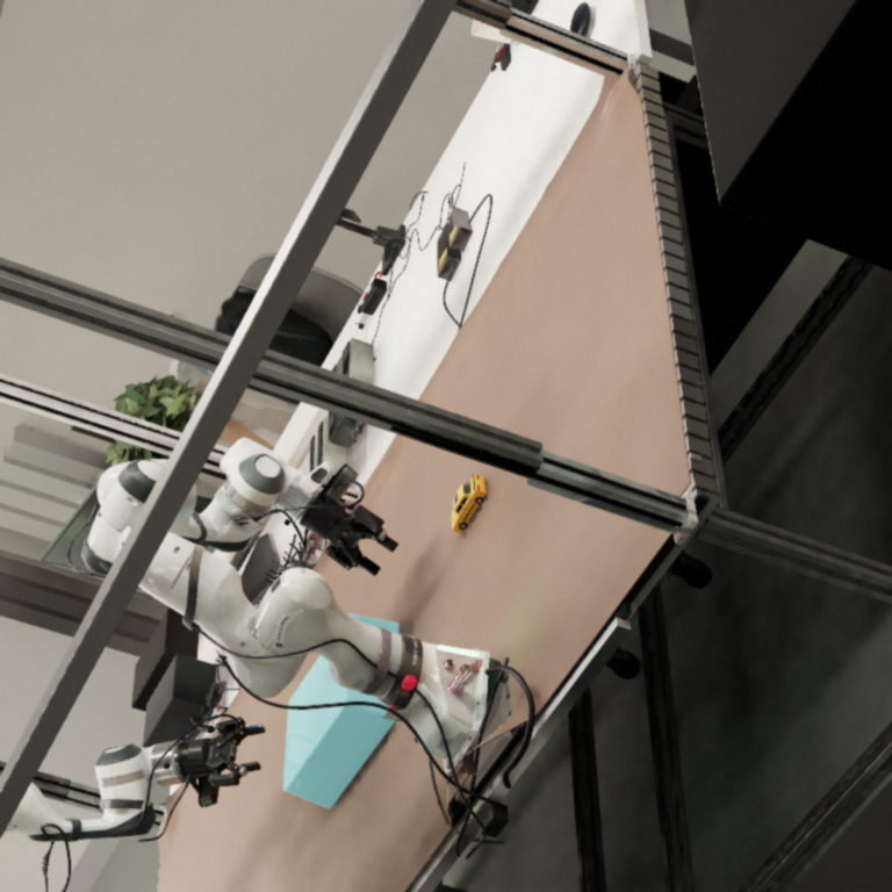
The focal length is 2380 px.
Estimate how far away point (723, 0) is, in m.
4.18
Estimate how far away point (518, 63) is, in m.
5.05
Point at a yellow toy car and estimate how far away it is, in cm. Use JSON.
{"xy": [466, 493], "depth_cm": 433.4}
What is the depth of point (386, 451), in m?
5.00
